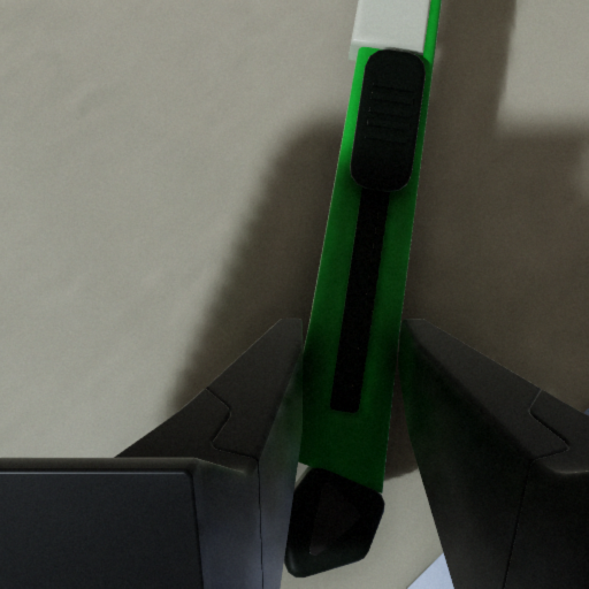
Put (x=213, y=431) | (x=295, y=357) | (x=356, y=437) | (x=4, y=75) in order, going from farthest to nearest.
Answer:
(x=4, y=75)
(x=356, y=437)
(x=295, y=357)
(x=213, y=431)

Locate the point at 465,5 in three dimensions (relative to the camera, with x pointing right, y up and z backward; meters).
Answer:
(0.048, 0.081, -0.166)

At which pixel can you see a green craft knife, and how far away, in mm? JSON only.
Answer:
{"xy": [357, 278], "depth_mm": 116}

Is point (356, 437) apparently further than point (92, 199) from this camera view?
No

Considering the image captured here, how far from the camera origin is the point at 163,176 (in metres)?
0.155

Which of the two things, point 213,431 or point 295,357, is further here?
point 295,357

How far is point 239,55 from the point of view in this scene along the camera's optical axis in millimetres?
163

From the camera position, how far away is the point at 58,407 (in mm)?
141

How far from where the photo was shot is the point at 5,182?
15.5 cm

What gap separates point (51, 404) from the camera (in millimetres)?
142

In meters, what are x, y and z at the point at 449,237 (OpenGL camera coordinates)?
(0.039, 0.014, -0.150)

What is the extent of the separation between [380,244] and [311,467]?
45 millimetres

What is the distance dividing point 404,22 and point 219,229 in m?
0.065

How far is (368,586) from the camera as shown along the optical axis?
13.2 cm

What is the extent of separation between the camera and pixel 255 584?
0.212 feet

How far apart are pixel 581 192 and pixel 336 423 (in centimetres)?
9.3

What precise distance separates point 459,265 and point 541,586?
0.317 ft

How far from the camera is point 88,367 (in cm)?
14.3
